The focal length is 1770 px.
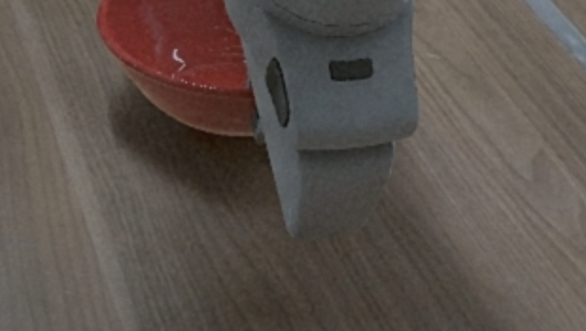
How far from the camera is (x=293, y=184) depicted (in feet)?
2.83

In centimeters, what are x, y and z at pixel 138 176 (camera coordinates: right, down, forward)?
(-8.5, 0.6, 99.5)

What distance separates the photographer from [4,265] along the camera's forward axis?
3.001 feet

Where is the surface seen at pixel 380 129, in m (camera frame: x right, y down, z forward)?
(0.041, -0.017, 0.834)

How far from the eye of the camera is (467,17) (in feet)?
3.92

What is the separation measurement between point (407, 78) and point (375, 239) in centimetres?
14.5

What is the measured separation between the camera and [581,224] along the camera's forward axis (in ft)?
3.25

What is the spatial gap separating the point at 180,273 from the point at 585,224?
0.765ft

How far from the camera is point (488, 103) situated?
43.24 inches

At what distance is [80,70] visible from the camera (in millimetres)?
1090

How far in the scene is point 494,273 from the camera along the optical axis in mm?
942

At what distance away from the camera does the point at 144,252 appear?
934 mm

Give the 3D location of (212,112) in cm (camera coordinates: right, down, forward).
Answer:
(-4.4, -2.9, 97.8)

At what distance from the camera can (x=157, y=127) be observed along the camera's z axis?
1.04 meters

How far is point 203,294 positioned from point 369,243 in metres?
0.10
